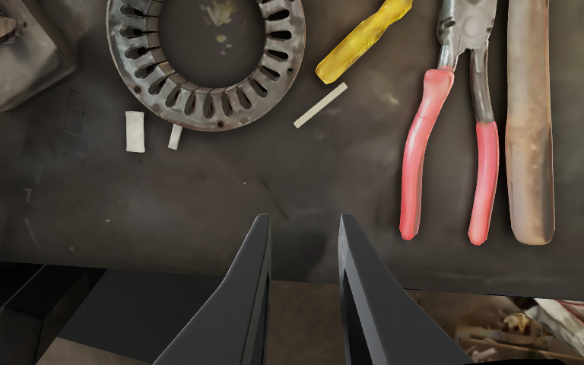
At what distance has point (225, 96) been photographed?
337 millimetres

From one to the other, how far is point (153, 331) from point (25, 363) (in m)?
0.439

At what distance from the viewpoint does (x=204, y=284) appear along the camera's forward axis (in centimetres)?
96.6

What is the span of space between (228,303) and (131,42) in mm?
262

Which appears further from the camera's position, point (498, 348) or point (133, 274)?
point (498, 348)

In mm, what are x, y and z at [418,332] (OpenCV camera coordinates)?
(22, 27, 83)

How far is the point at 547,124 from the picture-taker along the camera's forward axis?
327mm

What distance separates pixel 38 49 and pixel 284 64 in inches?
6.55

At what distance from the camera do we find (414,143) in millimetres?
343

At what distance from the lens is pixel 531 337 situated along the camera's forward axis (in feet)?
3.929

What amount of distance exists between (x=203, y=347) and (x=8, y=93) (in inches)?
12.57

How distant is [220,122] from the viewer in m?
0.324

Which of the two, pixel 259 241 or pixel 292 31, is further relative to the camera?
pixel 292 31

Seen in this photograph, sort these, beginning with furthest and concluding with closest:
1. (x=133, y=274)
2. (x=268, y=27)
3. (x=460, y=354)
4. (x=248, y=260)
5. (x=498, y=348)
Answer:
(x=498, y=348) > (x=133, y=274) > (x=268, y=27) > (x=248, y=260) > (x=460, y=354)

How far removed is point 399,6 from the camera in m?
0.310

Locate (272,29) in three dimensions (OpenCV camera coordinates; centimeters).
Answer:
(-1.3, -10.0, 30.5)

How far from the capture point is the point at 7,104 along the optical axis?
328 mm

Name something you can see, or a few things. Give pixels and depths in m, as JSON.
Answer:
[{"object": "yellow screwdriver", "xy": [372, 30], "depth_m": 0.315}, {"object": "red handled pliers", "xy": [457, 26], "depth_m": 0.321}, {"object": "brown wooden handled hammer", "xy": [534, 172], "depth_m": 0.336}, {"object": "grey slotted metal ring", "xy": [231, 119], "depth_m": 0.323}, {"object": "thin pale stick", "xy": [343, 85], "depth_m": 0.342}]
